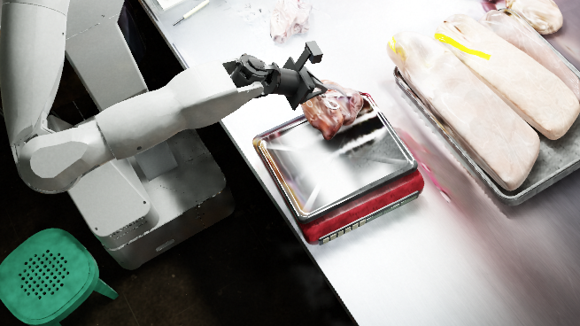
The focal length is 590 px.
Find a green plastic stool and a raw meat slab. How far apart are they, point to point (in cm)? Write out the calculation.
Green plastic stool: at (38, 245), depth: about 208.3 cm
Raw meat slab: at (479, 105), depth: about 140.2 cm
Gap in the image plane: about 138.0 cm
Depth gap = 208.3 - 140.2 = 68.1 cm
Distance = sqrt(gap in the image plane^2 + depth gap^2) = sqrt(138.0^2 + 68.1^2) = 153.9 cm
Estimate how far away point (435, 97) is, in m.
1.429
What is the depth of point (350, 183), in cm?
136.2
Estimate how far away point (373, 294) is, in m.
1.338
